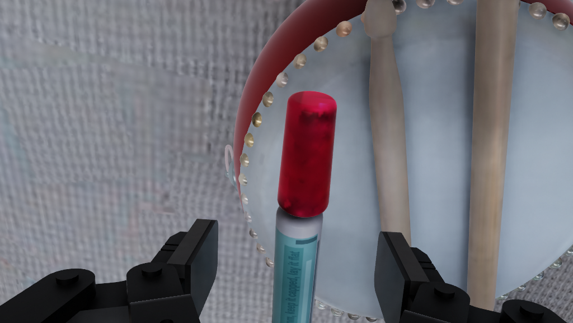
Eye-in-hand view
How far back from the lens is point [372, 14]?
About 18.1 cm from the camera.

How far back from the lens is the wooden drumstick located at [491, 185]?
About 21.8 cm from the camera.

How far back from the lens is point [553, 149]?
About 22.7 cm from the camera.

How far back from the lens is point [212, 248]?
About 14.7 cm from the camera.

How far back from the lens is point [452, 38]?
About 19.8 cm from the camera.

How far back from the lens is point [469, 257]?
About 25.2 cm from the camera.

